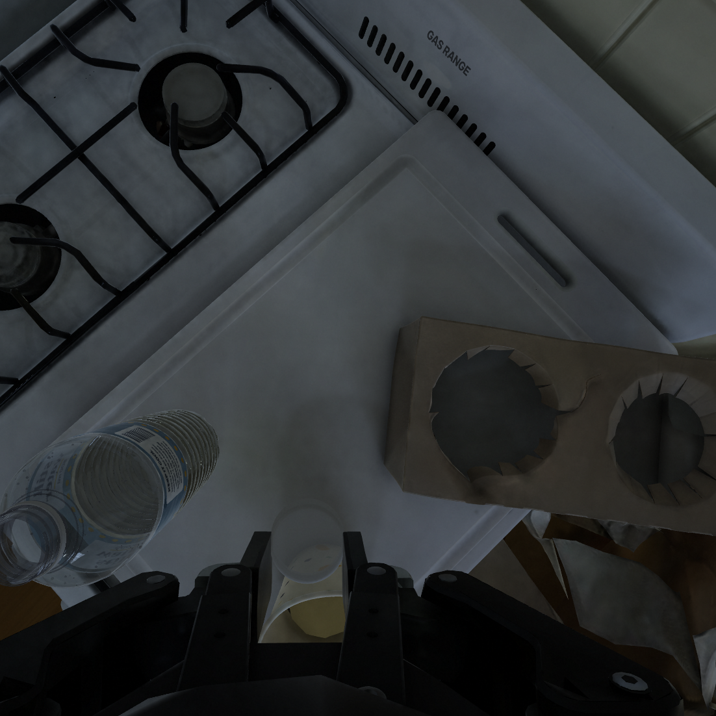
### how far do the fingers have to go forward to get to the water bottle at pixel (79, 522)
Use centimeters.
~0.8cm.

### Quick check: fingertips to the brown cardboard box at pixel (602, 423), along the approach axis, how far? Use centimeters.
~11.6cm.

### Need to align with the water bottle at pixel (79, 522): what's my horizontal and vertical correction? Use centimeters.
Left by 8.9cm, up by 1.1cm.

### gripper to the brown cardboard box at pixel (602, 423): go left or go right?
Right.

